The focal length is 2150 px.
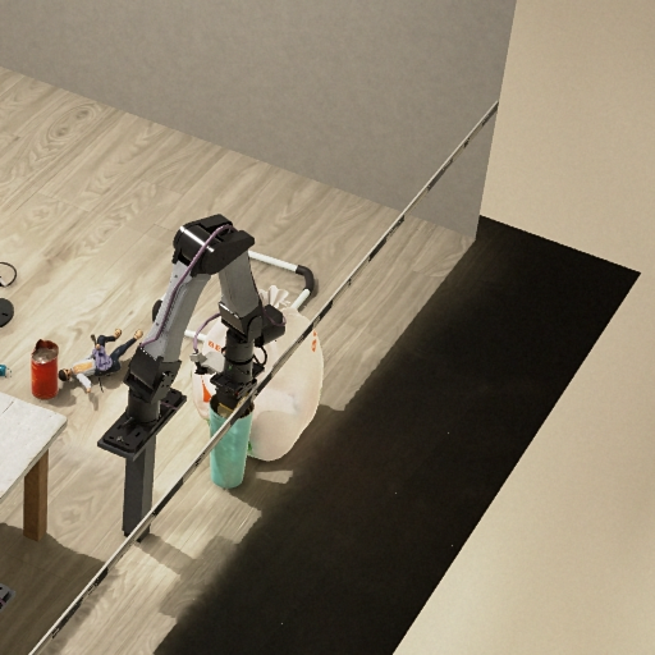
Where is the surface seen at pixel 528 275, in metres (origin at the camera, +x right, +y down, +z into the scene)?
(0.484, -0.124, 5.156)

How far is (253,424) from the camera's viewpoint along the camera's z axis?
449.9 cm

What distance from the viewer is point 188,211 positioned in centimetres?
522.4

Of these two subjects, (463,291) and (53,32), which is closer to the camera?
(463,291)

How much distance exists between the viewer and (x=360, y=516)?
14.590ft

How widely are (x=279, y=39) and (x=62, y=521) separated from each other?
1.441 metres

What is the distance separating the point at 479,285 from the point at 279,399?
831mm

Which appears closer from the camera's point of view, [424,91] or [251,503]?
[251,503]

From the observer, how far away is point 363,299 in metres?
5.018

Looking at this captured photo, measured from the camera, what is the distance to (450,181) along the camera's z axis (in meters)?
5.192

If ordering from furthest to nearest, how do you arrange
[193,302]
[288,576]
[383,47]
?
[383,47] > [288,576] > [193,302]

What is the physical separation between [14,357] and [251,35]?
104.9cm

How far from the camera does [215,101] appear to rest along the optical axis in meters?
5.387

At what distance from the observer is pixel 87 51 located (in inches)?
216.02

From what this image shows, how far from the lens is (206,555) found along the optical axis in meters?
4.314

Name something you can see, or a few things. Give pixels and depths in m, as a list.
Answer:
- red cut can (47, 374): 4.584 m

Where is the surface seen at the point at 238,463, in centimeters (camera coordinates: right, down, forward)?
(-18.4, 28.1, 442.8)

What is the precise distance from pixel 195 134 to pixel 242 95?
0.206m
